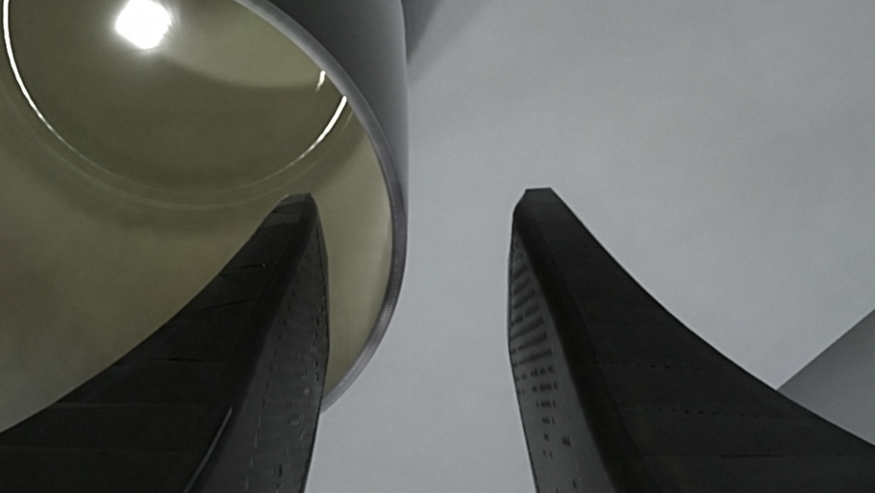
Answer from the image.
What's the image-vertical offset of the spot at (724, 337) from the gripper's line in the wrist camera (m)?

0.090 m down

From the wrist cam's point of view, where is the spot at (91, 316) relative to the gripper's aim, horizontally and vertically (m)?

0.061 m to the left and 0.035 m down

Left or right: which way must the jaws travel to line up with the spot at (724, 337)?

right

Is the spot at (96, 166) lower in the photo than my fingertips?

no

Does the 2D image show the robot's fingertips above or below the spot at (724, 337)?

above

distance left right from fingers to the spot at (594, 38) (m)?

0.040 m to the right

